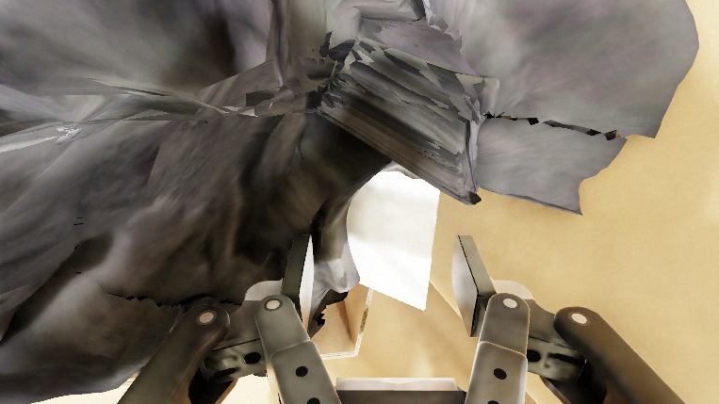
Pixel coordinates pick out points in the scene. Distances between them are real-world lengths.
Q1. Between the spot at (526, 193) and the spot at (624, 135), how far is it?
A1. Approx. 3.4 centimetres.

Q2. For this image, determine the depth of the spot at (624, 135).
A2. Approx. 11.0 centimetres.

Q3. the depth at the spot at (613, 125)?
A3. Approx. 11.0 centimetres.

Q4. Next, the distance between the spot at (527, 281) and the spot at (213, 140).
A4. Approx. 13.2 centimetres.

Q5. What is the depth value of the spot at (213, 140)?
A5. Approx. 11.6 centimetres.

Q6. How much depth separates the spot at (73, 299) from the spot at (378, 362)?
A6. Approx. 16.1 centimetres.

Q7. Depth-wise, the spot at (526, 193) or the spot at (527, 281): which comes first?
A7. The spot at (526, 193).

